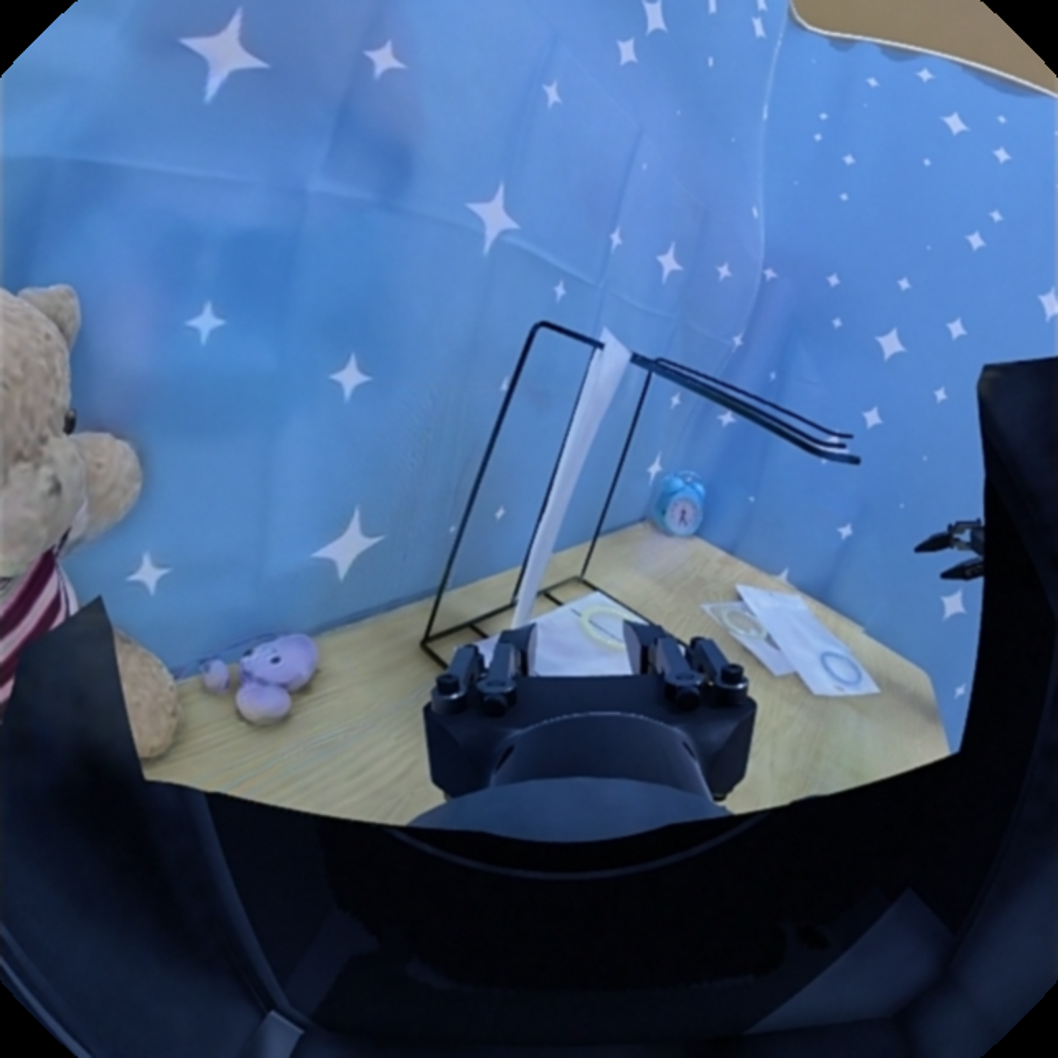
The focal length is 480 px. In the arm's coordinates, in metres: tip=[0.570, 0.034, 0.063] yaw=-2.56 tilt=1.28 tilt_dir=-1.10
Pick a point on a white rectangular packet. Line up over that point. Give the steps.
White rectangular packet: pixel (607, 369)
Going straight down, the gripper lands at: (505, 793)
Error right in the image: about -0.022 m, after correcting for the viewing angle (in raw pixels, the point is right of the landing spot)
Error up in the image: about 0.047 m
Image right, in the arm's axes = (cos(yaw), sin(yaw)) = (cos(-2.56), sin(-2.56)) = (-0.836, -0.549)
Image up, in the arm's axes = (-sin(yaw), cos(yaw)) = (0.549, -0.836)
Move = error right * image right + error up * image up = -0.022 * (-0.836, -0.549) + 0.047 * (0.549, -0.836) = (0.044, -0.027) m
New position = tip + move = (0.570, 0.034) + (0.044, -0.027) = (0.614, 0.007) m
Distance to move = sqrt(0.044^2 + (-0.027)^2) = 0.052 m
Lined up already (within 0.02 m)? 0.052 >= 0.02, so no
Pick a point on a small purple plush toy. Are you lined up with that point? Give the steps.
Small purple plush toy: pixel (265, 663)
Going straight down, the gripper lands at: (505, 793)
Error right in the image: about -0.189 m
Error up in the image: about 0.026 m
Image right, in the arm's axes = (cos(yaw), sin(yaw)) = (cos(-2.56), sin(-2.56)) = (-0.836, -0.549)
Image up, in the arm's axes = (-sin(yaw), cos(yaw)) = (0.549, -0.836)
Move = error right * image right + error up * image up = -0.189 * (-0.836, -0.549) + 0.026 * (0.549, -0.836) = (0.172, 0.082) m
New position = tip + move = (0.570, 0.034) + (0.172, 0.082) = (0.742, 0.116) m
Distance to move = sqrt(0.172^2 + 0.082^2) = 0.191 m
Lined up (within 0.02 m)? 0.191 >= 0.02, so no
